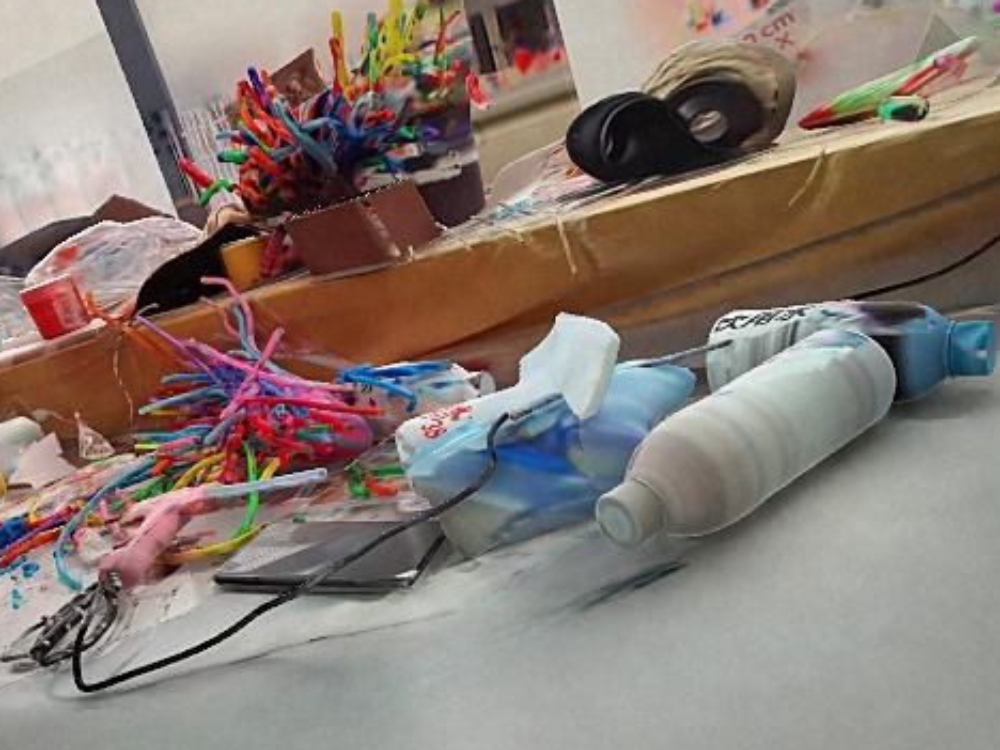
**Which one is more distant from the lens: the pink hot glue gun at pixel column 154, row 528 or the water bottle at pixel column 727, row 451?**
Looks like the pink hot glue gun.

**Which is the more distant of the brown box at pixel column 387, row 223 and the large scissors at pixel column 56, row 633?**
Probably the brown box.

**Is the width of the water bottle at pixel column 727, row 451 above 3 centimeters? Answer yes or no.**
Yes

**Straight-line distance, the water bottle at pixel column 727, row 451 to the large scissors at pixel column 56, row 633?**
I'd say 40.4 centimeters.

